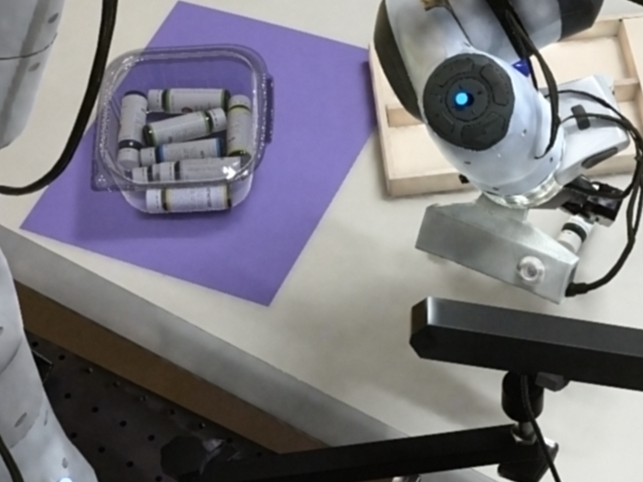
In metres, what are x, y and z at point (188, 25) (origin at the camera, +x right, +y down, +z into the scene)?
(-0.135, -0.220, 2.049)

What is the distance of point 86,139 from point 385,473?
662 mm

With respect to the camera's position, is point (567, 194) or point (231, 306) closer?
point (567, 194)

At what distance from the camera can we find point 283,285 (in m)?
1.824

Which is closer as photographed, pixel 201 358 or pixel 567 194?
pixel 567 194

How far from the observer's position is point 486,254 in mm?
1617

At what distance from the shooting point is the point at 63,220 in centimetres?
189.4

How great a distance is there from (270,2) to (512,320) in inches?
31.82

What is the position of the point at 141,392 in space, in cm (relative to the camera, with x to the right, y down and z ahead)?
(-15.4, 12.9, 172.4)

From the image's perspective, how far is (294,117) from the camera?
1.955 meters

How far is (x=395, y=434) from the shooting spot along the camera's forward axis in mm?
1713

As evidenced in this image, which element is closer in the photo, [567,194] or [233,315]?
[567,194]

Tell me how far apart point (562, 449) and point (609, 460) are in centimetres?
4.0

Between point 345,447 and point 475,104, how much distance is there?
0.267m

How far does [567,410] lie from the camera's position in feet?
5.611

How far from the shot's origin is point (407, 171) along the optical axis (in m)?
1.896

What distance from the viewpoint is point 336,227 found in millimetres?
1863
